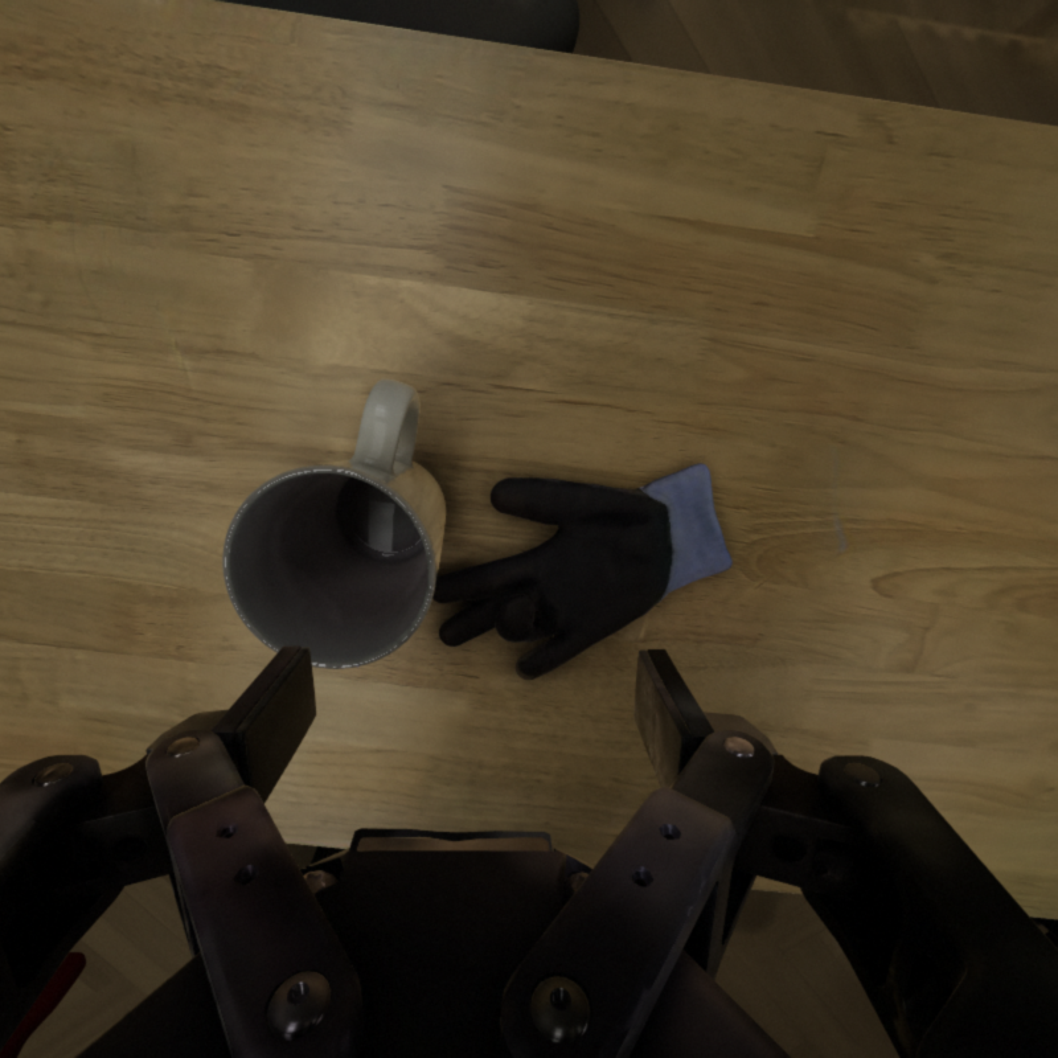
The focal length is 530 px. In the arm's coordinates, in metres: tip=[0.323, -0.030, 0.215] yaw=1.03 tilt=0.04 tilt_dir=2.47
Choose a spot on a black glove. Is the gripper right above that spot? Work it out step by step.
Black glove: at (626, 536)
Spot straight below the gripper: (488, 519)
Gap right in the picture: about 0.084 m
Gap up in the picture: about -0.007 m
Picture right, in the arm's axes = (cos(yaw), sin(yaw)) = (cos(1.03), sin(1.03)) = (0.515, 0.857)
Picture up, in the arm's axes = (-sin(yaw), cos(yaw)) = (-0.857, 0.515)
Move = gap right * picture right + gap up * picture up = 0.084 * (0.515, 0.857) + (-0.007) * (-0.857, 0.515) = (0.049, 0.068) m
Goal = tip + move = (0.323, -0.030) + (0.049, 0.068) = (0.372, 0.038) m
Distance to move = sqrt(0.049^2 + 0.068^2) = 0.084 m
Lined up (within 0.02 m)? 0.084 >= 0.02, so no
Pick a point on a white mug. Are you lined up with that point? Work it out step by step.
White mug: at (355, 530)
Spot straight below the gripper: (488, 519)
Gap right in the picture: about -0.082 m
Gap up in the picture: about -0.006 m
Picture right, in the arm's axes = (cos(yaw), sin(yaw)) = (cos(1.03), sin(1.03)) = (0.515, 0.857)
Picture up, in the arm's axes = (-sin(yaw), cos(yaw)) = (-0.857, 0.515)
Move = gap right * picture right + gap up * picture up = -0.082 * (0.515, 0.857) + (-0.006) * (-0.857, 0.515) = (-0.037, -0.073) m
Goal = tip + move = (0.323, -0.030) + (-0.037, -0.073) = (0.286, -0.103) m
Distance to move = sqrt((-0.037)^2 + (-0.073)^2) = 0.082 m
Lined up (within 0.02 m)? 0.082 >= 0.02, so no
